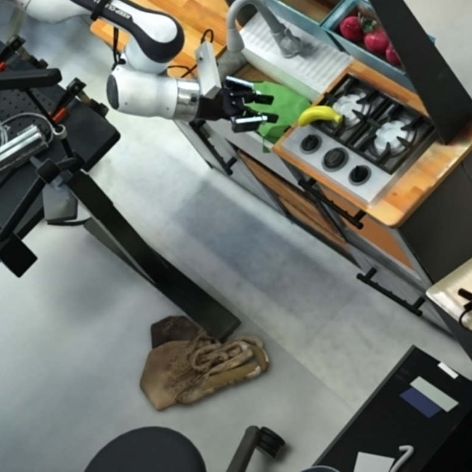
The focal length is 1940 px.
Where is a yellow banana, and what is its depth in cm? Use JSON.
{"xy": [328, 112], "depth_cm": 400.2}
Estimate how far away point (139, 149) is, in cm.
514.8
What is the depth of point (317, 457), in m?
4.303
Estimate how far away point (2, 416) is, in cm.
483.1
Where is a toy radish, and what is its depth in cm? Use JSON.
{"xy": [354, 30], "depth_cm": 396.4}
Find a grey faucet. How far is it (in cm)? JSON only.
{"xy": [238, 46], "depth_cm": 413.2}
